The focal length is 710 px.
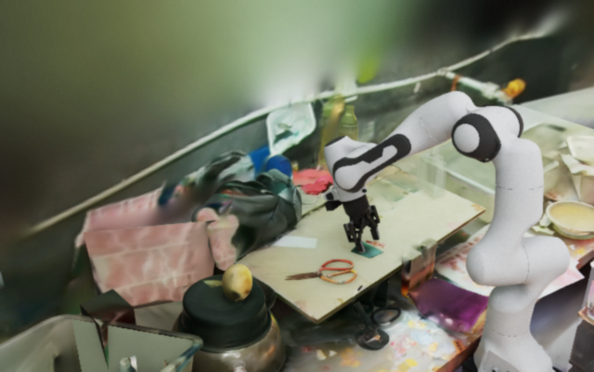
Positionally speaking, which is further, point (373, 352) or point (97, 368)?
point (373, 352)

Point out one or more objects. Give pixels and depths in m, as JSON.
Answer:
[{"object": "yellow fruit", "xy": [238, 290], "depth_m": 1.817}, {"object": "grey bag", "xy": [247, 204], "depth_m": 2.111}]

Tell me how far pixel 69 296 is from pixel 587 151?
2025 millimetres

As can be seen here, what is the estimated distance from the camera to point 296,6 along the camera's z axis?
7.419 feet

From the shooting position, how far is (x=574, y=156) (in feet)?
8.61

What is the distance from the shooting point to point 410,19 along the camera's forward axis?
8.783 ft

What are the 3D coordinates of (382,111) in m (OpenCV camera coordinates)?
(0.335, -0.291, 2.763)

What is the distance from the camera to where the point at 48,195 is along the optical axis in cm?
189.7

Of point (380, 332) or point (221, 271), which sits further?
point (221, 271)

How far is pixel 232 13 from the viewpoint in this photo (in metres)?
2.10

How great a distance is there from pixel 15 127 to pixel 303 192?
96.7 centimetres

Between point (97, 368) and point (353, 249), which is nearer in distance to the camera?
point (97, 368)

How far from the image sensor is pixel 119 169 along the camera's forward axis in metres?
2.02

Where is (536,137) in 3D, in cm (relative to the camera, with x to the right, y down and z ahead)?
(106.1, -21.5, 313.4)

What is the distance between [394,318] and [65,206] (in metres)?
0.98

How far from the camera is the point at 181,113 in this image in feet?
6.89

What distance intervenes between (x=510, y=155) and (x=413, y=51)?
1.21 m

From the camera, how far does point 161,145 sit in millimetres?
2091
